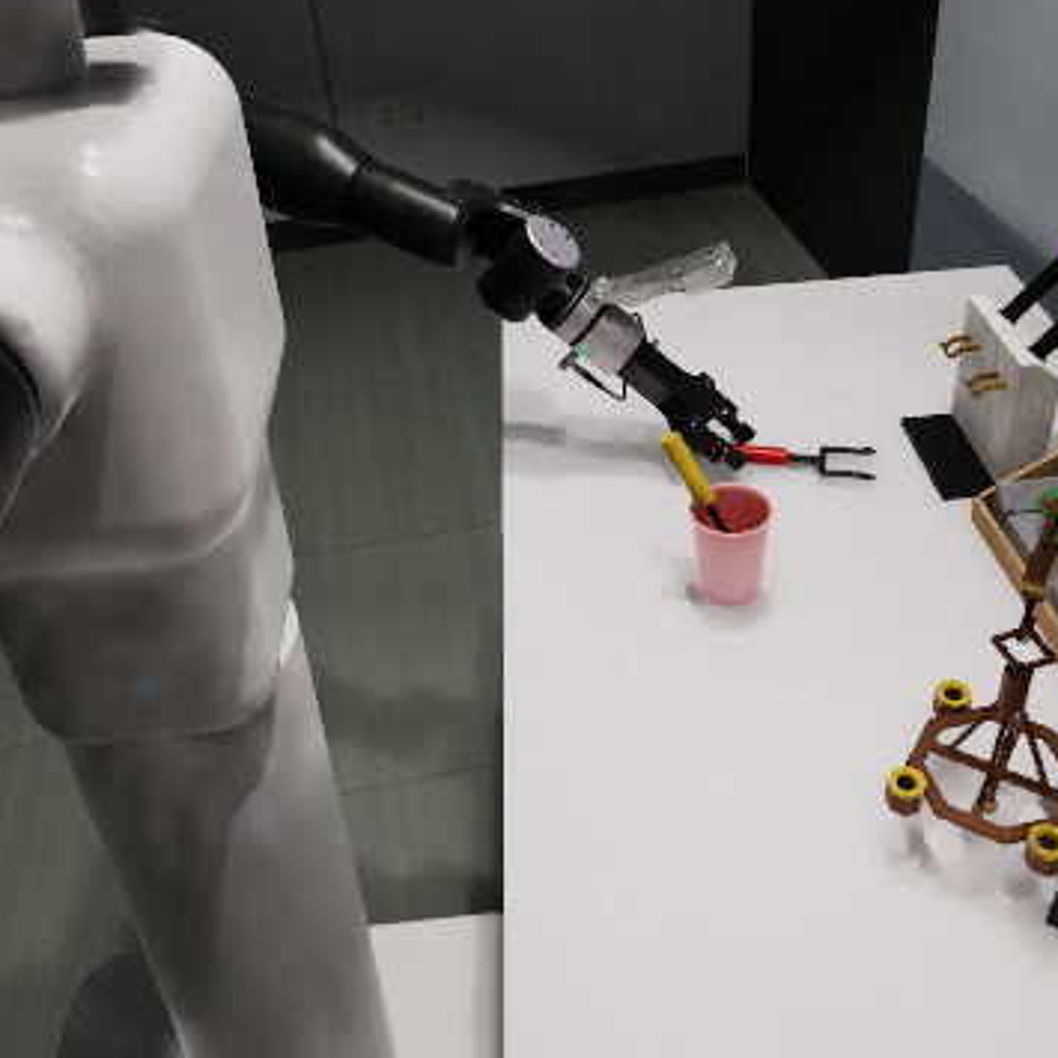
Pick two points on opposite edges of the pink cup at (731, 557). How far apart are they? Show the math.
Actual size ≈ 10.2 cm
Endpoints: (731, 483), (731, 607)
Size in the image = 607 - 483 = 124 px
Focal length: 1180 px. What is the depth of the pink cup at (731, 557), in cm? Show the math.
Depth = focal length * actual size / size in the image = 1180 * 10.2 / 124 = 97.1 cm
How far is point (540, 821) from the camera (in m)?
0.82
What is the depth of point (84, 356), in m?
0.52
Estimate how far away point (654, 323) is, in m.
1.37
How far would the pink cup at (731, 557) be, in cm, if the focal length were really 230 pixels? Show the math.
Depth = focal length * actual size / size in the image = 230 * 10.2 / 124 = 18.9 cm
